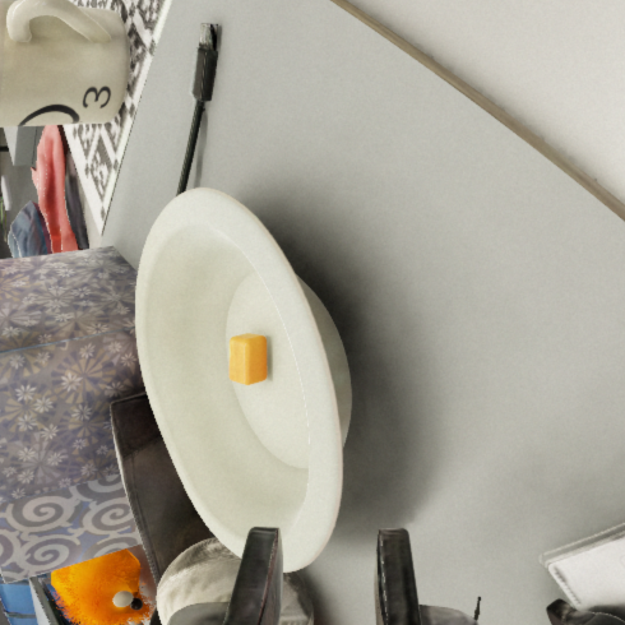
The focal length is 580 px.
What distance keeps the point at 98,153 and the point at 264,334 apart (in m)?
0.243

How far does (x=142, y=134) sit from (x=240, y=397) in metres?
0.168

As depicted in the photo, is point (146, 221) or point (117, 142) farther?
point (117, 142)

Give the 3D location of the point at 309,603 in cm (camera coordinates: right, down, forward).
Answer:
(-0.3, 14.7, 27.0)

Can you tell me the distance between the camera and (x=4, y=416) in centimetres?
28.3

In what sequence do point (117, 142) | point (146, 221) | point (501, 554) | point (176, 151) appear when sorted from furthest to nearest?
point (117, 142)
point (146, 221)
point (176, 151)
point (501, 554)

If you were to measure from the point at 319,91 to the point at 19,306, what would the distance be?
0.212 metres

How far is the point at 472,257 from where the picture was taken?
0.166m

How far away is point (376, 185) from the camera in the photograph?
0.190 metres

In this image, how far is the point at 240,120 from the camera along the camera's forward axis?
0.245m

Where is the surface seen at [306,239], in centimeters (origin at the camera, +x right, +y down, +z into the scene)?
(-0.2, -2.8, 22.5)

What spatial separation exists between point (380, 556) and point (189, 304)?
18.1 centimetres

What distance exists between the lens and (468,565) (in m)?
0.192

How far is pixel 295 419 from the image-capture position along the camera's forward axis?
25.2cm

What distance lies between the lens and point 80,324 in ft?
0.986

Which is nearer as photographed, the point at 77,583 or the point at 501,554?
the point at 501,554

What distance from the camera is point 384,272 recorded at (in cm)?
19.6

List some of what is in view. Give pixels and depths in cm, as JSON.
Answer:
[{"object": "beige bowl", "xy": [205, 241], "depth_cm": 23.9}, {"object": "orange fluffy toy", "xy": [114, 582], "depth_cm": 44.8}, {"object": "beige mug", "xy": [58, 38], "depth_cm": 31.0}]
